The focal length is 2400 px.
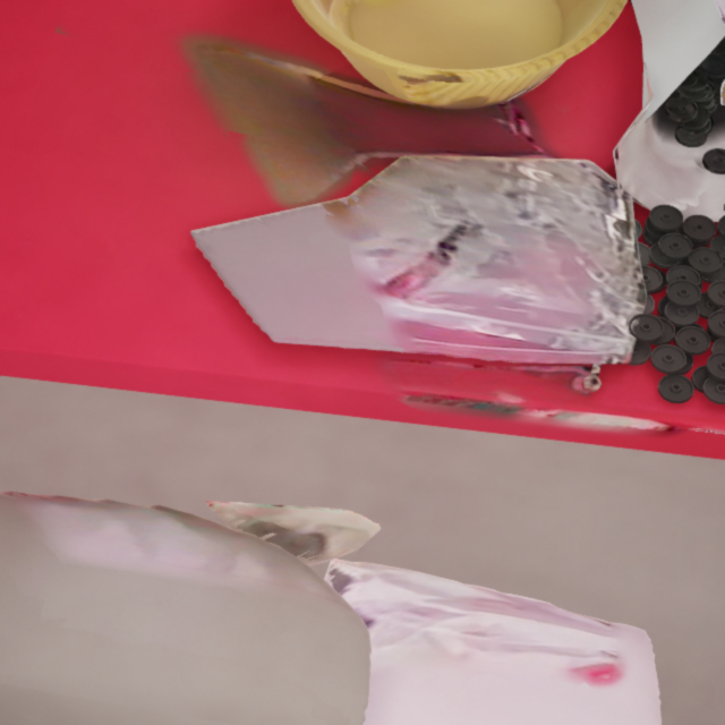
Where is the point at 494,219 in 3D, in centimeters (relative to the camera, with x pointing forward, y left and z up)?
(243.6, -13.4, 14.5)

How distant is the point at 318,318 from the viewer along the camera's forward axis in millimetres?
2347

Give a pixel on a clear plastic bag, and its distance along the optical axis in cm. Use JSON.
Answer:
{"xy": [513, 222], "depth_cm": 243.4}

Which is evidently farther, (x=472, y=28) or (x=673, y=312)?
(x=472, y=28)

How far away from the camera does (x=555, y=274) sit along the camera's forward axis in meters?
2.39

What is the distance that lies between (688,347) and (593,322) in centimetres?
9.6

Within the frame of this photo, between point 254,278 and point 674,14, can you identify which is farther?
point 674,14

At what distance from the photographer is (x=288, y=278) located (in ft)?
7.81

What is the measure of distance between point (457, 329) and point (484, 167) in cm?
22.5

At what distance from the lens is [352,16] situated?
8.699 ft

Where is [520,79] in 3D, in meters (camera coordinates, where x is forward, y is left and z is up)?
(2.504, -0.165, 0.294)

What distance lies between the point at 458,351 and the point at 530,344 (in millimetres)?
71

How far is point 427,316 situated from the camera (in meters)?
2.35

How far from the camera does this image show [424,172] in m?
2.48

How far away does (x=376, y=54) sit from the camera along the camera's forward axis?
2473mm

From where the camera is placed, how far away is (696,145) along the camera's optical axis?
2533 millimetres

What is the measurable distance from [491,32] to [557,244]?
1.087ft
